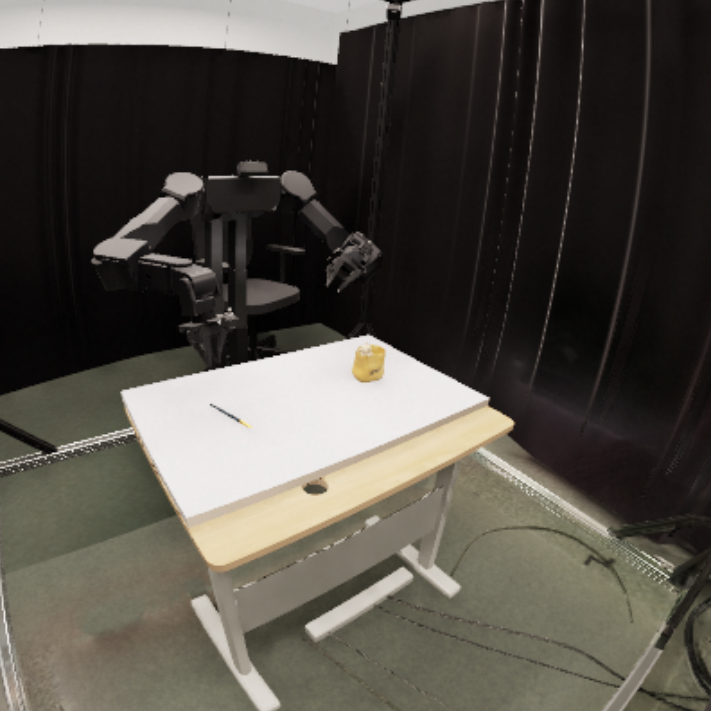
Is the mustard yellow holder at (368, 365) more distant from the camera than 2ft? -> yes
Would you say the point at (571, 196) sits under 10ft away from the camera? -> yes
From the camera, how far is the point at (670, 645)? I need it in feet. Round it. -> 3
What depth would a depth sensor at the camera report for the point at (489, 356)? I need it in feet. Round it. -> 8
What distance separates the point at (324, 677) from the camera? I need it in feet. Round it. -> 3
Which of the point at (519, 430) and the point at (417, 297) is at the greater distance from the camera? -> point at (417, 297)
